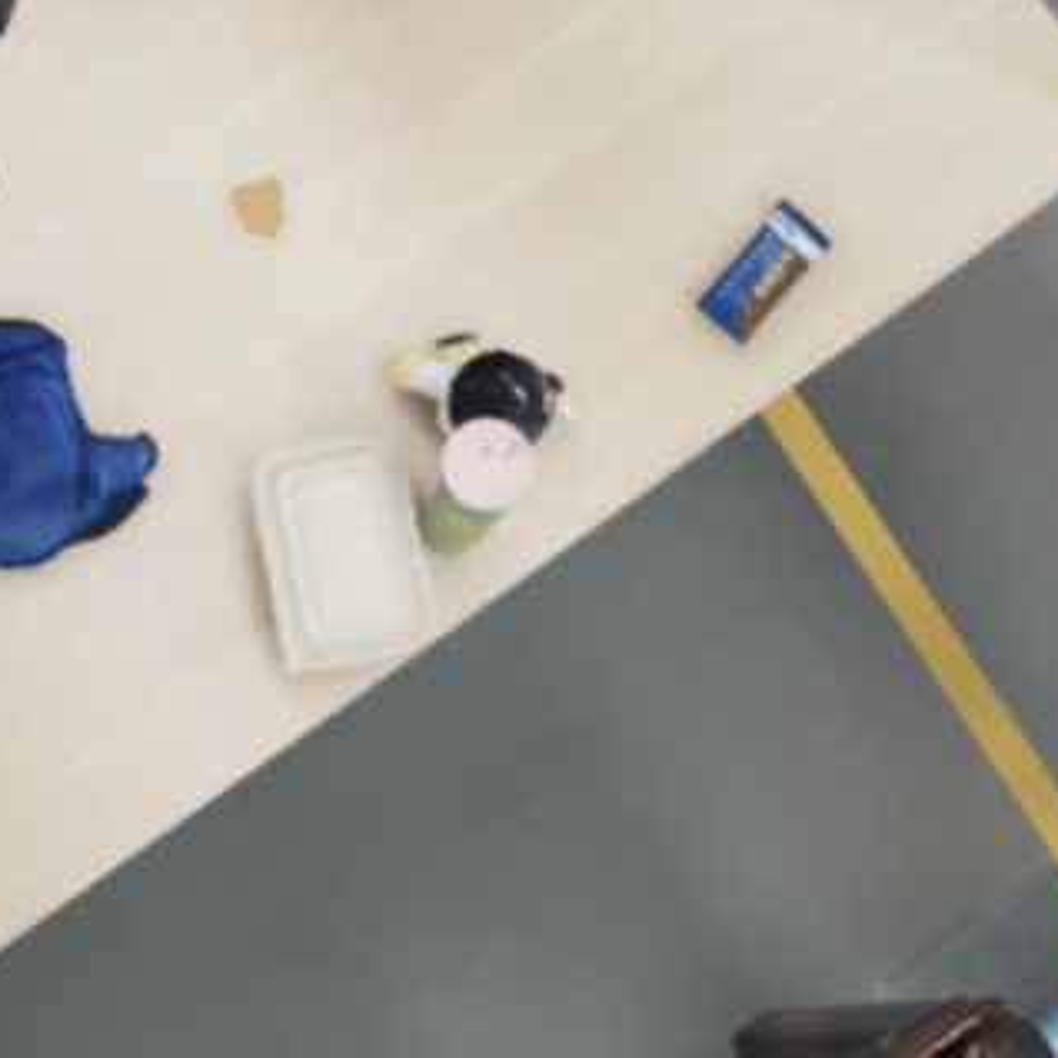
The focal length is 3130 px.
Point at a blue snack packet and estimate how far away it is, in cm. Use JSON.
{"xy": [780, 251], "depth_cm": 259.1}
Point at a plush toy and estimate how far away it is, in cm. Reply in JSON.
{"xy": [484, 397], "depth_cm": 241.9}
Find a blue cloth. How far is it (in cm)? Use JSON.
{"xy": [11, 434], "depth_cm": 242.8}
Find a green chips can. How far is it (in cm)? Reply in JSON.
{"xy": [437, 510], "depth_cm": 241.0}
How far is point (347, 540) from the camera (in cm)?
245.5
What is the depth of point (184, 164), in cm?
256.6
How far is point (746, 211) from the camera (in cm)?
263.1
